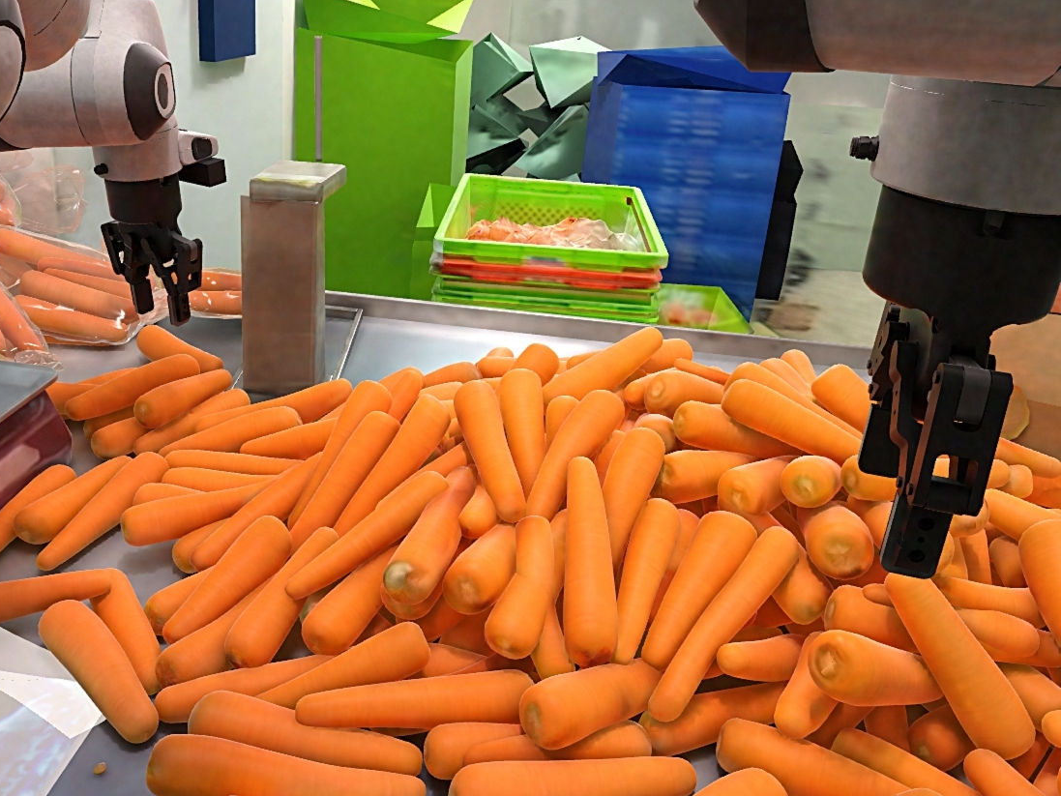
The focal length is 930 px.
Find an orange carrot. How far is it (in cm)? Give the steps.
Pixel: (441, 542)
Opposite edges: (416, 523), (456, 550)
Size in the image = √((456 - 416)² + (550 - 523)²) = 48 px
True size ≈ 4.0 cm
Depth = focal length × true size / size in the image = 930 × 4.0 / 48 = 77.5 cm
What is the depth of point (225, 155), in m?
2.390
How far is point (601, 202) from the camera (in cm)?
214.4
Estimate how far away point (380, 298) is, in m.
1.615
